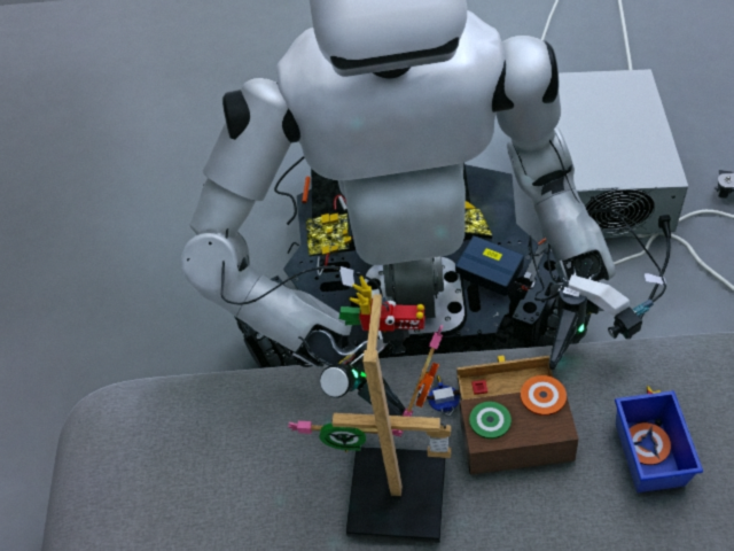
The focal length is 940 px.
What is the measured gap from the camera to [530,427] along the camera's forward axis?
126.9 cm

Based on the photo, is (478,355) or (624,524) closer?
(624,524)

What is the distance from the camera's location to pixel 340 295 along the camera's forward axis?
1789 mm

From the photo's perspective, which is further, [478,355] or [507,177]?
[507,177]

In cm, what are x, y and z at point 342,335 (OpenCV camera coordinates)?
(-3.3, 8.1, 126.2)

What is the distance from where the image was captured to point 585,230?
136.2 cm

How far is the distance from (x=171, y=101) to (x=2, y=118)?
1.388 feet

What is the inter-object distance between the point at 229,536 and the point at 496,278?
0.712m

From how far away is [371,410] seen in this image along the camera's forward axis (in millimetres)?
1385

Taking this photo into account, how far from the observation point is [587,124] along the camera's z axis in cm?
193.0

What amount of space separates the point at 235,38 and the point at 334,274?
0.909m

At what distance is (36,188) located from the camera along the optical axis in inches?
86.19

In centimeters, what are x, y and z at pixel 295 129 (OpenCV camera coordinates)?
(-9.1, -18.5, 119.3)

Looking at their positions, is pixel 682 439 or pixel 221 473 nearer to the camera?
pixel 682 439

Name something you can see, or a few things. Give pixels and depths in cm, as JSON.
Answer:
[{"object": "orange disc", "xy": [551, 396], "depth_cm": 129.2}, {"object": "stand", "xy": [408, 480], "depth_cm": 128.7}, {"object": "reel", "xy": [442, 437], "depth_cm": 117.6}, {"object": "bin", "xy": [664, 403], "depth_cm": 129.9}, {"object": "chest", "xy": [515, 450], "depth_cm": 125.7}, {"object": "green disc", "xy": [483, 423], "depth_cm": 127.5}]

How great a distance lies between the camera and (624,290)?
6.216 ft

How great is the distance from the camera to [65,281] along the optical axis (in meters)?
2.027

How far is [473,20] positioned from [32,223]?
1311 millimetres
